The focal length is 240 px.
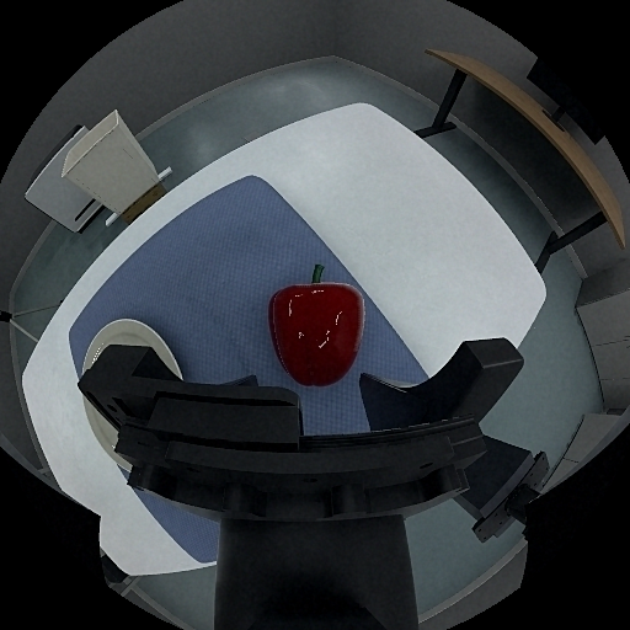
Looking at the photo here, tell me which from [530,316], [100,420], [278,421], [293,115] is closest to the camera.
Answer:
[278,421]

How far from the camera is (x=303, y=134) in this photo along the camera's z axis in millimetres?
353

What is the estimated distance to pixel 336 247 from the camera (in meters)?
0.303

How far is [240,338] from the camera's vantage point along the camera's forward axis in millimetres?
233

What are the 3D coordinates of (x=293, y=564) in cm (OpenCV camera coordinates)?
(-0.4, 5.0, 2.8)

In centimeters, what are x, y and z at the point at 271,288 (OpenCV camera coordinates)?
(-4.6, -2.8, 24.4)

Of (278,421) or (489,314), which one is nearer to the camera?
(278,421)

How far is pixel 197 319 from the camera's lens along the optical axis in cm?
23.7

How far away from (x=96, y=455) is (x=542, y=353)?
197.9cm

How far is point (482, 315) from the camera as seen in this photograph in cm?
28.6

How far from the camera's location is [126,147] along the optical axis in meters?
0.603

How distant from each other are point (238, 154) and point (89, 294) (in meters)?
0.381

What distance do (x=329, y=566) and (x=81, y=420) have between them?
504mm

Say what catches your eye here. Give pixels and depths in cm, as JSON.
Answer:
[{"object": "red pepper", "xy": [311, 319], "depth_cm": 16.5}, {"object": "beige bin", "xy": [113, 161], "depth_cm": 61.4}]

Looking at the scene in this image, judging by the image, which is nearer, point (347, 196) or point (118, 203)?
point (347, 196)

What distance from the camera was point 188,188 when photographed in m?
0.329

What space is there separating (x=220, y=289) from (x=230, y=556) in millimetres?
243

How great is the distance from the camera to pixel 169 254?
0.832 feet
